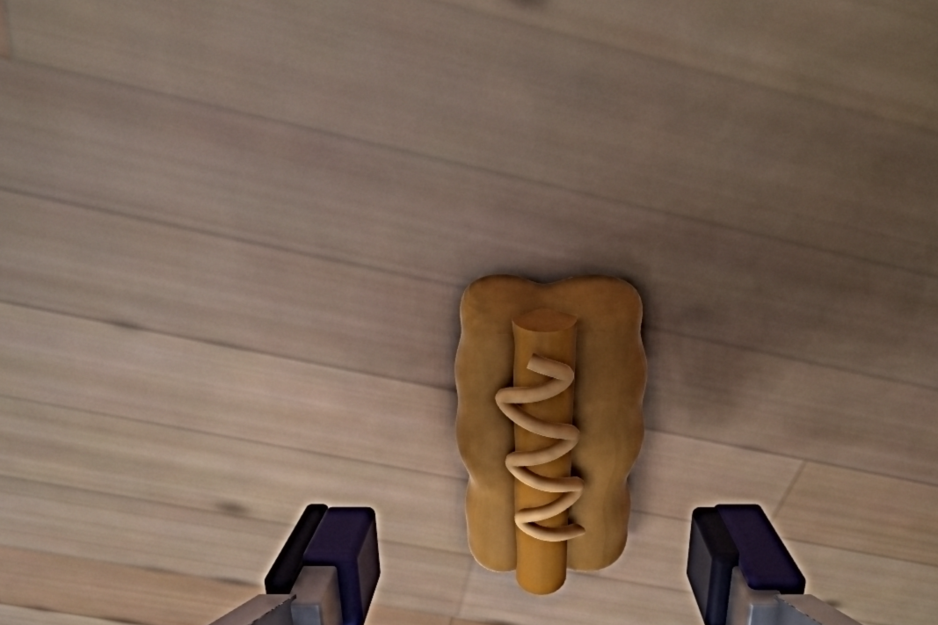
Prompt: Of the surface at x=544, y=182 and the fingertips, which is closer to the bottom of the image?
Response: the fingertips

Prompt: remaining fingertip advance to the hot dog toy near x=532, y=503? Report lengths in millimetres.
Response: around 16 millimetres

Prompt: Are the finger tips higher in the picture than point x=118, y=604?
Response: yes

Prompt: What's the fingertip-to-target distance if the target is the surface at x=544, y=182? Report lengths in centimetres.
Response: around 8.9 centimetres

